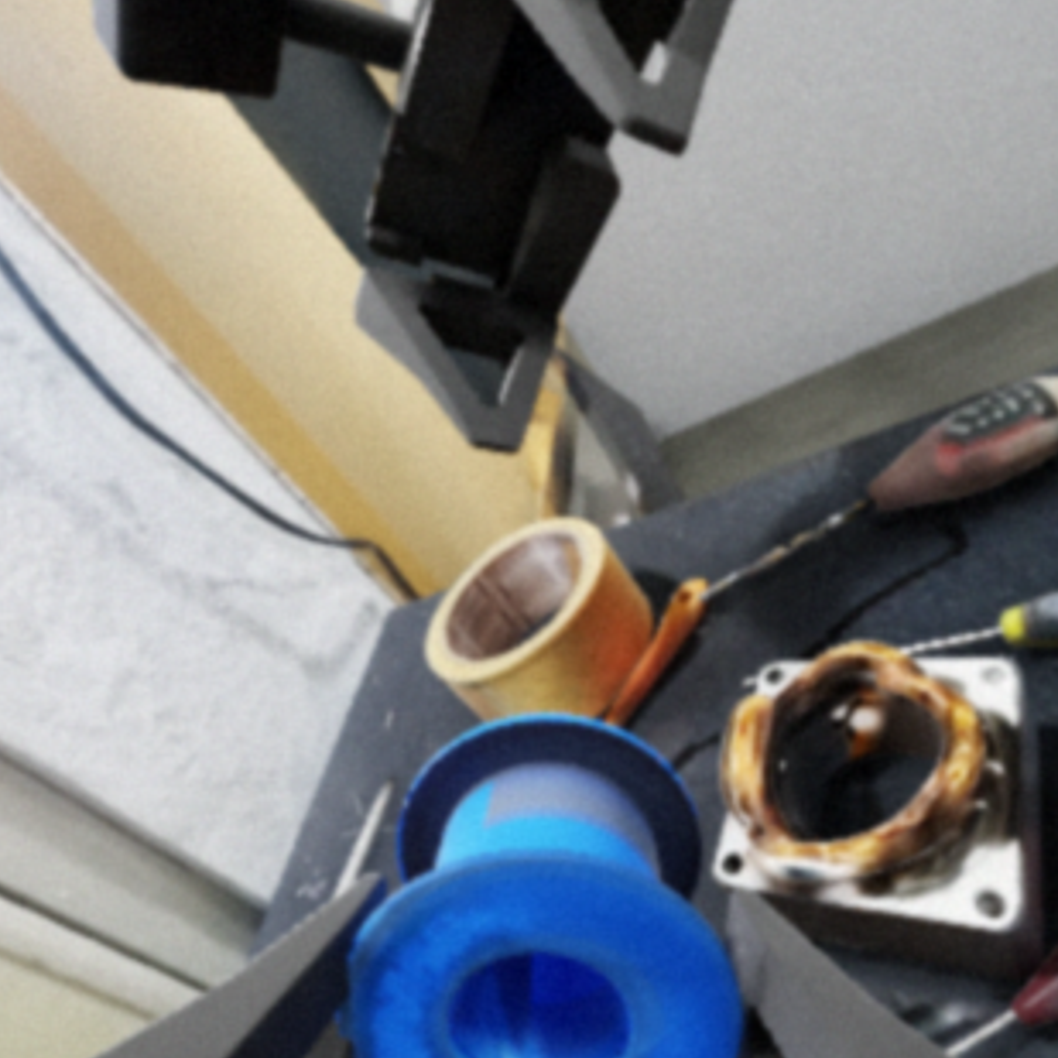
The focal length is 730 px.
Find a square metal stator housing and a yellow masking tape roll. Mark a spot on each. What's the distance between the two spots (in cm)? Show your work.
Square metal stator housing: pixel (785, 741), depth: about 23.9 cm
Yellow masking tape roll: pixel (594, 614), depth: about 32.5 cm
Difference in the image plane: about 6.8 cm
Depth difference = 32.5 - 23.9 = 8.6 cm
Straight-line distance = sqrt(difference in the image plane^2 + depth difference^2) = sqrt(6.8^2 + 8.6^2) = 11.0 cm
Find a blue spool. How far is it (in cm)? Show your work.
Location: (518, 946)
Opposite edges: (349, 994), (694, 907)
Size in pixels = sqrt((694 - 349)^2 + (994 - 907)^2) = 356 px
Physical size: about 4.3 cm
Depth = focal length * physical size / size in pixels = 730 * 4.3 / 356 = 8.8 cm
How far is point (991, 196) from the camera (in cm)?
151.5
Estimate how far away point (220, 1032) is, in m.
0.06
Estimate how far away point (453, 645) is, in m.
0.37
